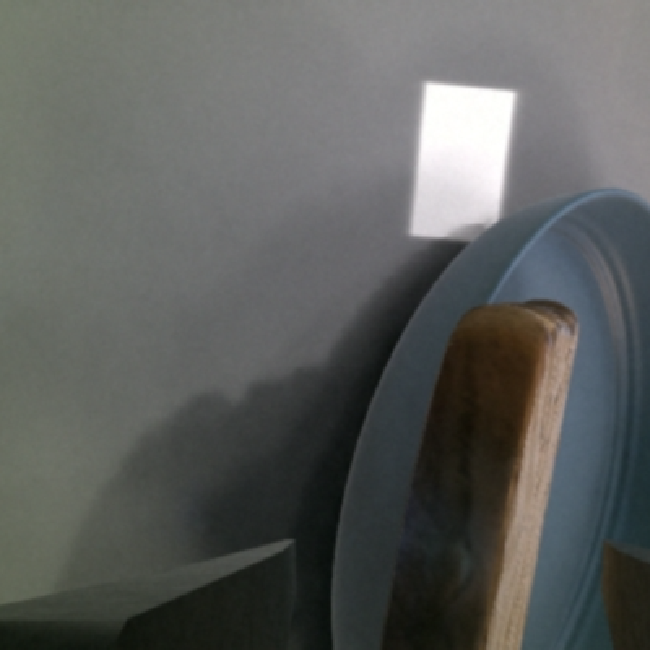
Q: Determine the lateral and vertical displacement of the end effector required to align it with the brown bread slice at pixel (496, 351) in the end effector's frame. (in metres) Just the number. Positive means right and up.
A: [0.010, 0.028]
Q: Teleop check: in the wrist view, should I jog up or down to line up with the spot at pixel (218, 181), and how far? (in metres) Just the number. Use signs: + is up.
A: 0.058
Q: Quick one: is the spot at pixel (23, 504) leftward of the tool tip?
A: Yes
